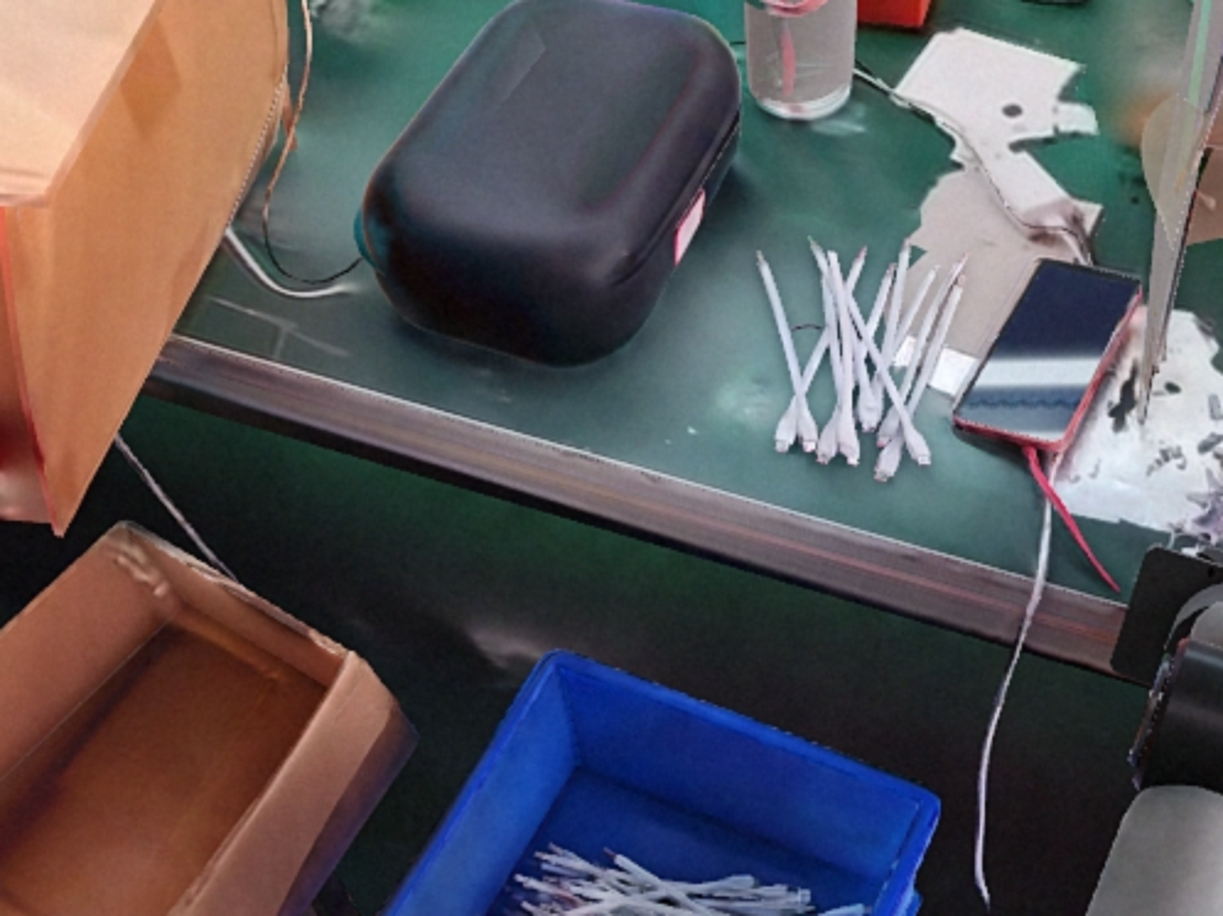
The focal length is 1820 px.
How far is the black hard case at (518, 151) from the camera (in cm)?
123.8
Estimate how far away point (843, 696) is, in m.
1.952
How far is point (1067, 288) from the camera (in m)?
1.229
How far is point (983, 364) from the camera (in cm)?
120.5
